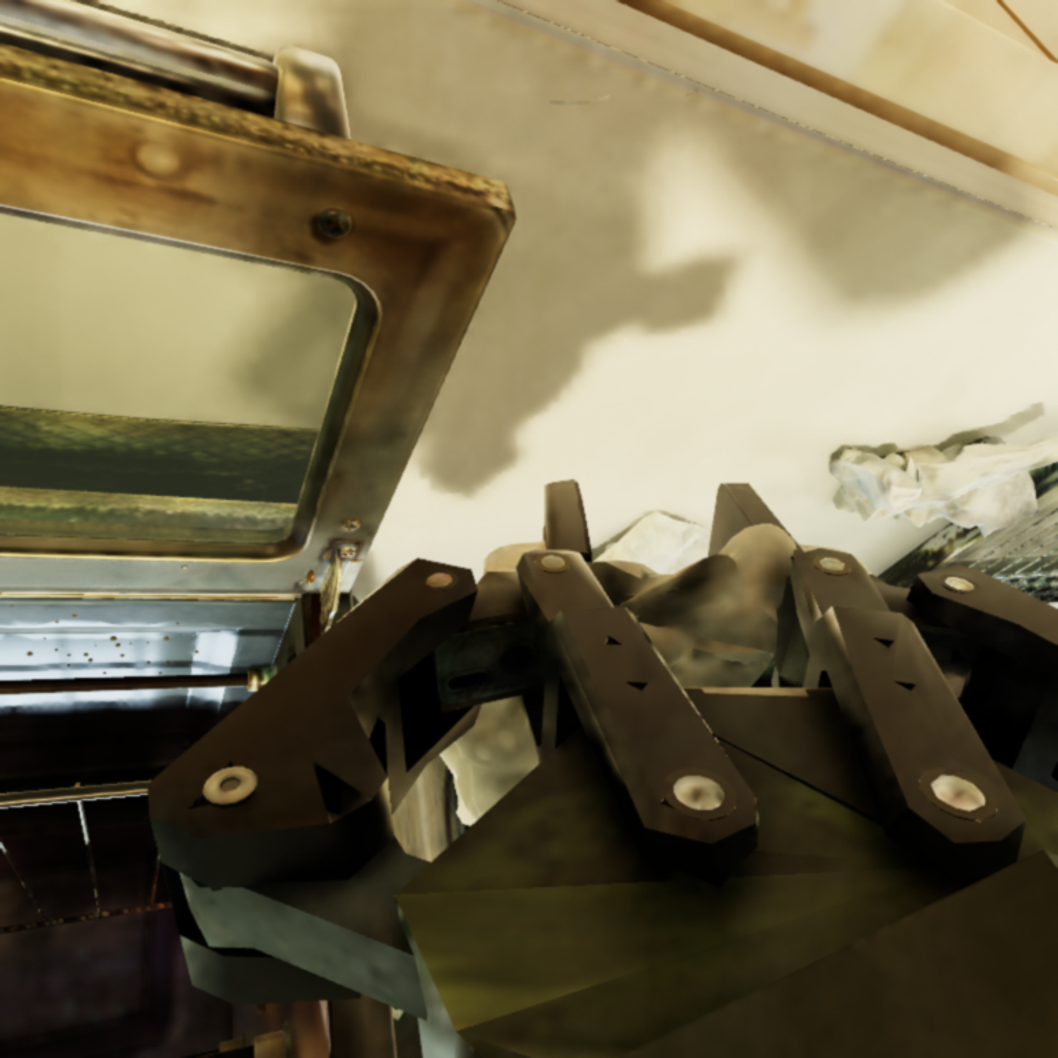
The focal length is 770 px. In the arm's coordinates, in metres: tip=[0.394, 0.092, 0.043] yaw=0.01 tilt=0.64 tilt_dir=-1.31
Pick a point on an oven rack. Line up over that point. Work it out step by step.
Oven rack: at (77, 790)
Going straight down, the gripper lands at: (519, 139)
Gap right in the picture ≈ -0.165 m
Gap up in the picture ≈ -0.104 m
Picture right, in the arm's axes = (cos(yaw), sin(yaw)) = (cos(0.01), sin(0.01)) = (1.000, 0.010)
Picture up, in the arm's axes = (-sin(yaw), cos(yaw)) = (-0.010, 1.000)
Move = gap right × picture right + gap up × picture up = -0.165 × (1.000, 0.010) + (-0.104) × (-0.010, 1.000) = (-0.164, -0.106) m
Target = tip + move = (0.394, 0.092) + (-0.164, -0.106) = (0.230, -0.014) m
Distance to move = √((-0.164)² + (-0.106)²) = 0.195 m
Lined up before the move (within 0.02 m)? 0.195 ≥ 0.02, so no
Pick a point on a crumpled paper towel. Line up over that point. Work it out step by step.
Crumpled paper towel: at (980, 467)
Going straight down, the gripper lands at: (519, 139)
Gap right in the picture ≈ 0.270 m
Gap up in the picture ≈ -0.206 m
Picture right, in the arm's axes = (cos(yaw), sin(yaw)) = (cos(0.01), sin(0.01)) = (1.000, 0.010)
Picture up, in the arm's axes = (-sin(yaw), cos(yaw)) = (-0.010, 1.000)
Move = gap right × picture right + gap up × picture up = 0.270 × (1.000, 0.010) + (-0.206) × (-0.010, 1.000) = (0.272, -0.203) m
Target = tip + move = (0.394, 0.092) + (0.272, -0.203) = (0.666, -0.111) m
Distance to move = √(0.272² + (-0.203)²) = 0.339 m
Lined up before the move (within 0.02 m)? 0.339 ≥ 0.02, so no
